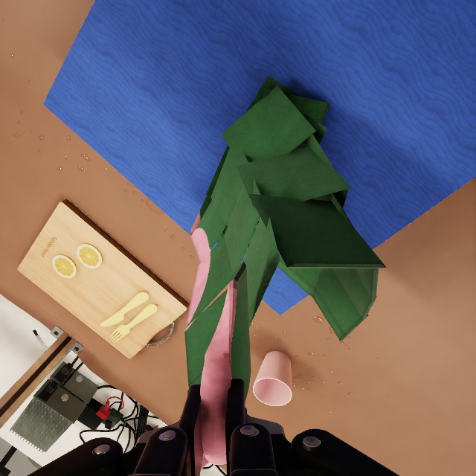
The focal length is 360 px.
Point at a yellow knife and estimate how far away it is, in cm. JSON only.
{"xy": [141, 296], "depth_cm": 75.2}
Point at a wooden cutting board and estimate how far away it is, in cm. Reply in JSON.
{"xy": [65, 236], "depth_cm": 73.6}
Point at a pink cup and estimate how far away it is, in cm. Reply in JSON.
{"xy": [274, 377], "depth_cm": 68.9}
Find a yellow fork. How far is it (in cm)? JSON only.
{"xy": [125, 330], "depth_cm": 81.6}
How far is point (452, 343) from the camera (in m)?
0.663
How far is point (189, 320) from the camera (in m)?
0.339
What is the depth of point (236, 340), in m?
0.182
